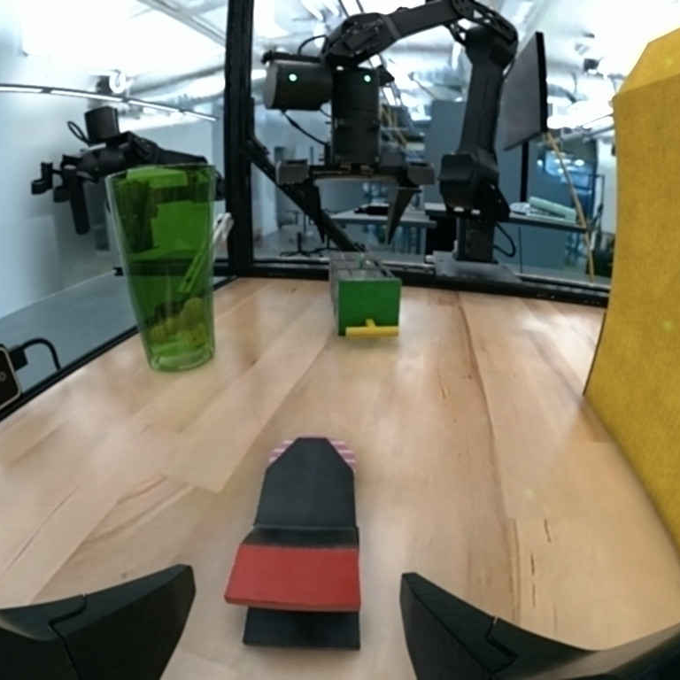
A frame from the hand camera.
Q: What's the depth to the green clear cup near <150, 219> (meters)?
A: 0.215
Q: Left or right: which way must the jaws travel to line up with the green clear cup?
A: left
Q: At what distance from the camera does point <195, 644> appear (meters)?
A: 0.090
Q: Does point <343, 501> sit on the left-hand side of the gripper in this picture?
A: No.
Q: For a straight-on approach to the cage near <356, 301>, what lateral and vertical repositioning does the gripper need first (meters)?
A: right by 0.032, then up by 0.126
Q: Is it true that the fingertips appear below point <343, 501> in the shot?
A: Yes.
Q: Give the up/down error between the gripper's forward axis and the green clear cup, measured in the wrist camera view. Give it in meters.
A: up by 0.161
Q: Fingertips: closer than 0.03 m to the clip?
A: Yes.
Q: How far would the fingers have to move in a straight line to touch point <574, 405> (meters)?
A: 0.237
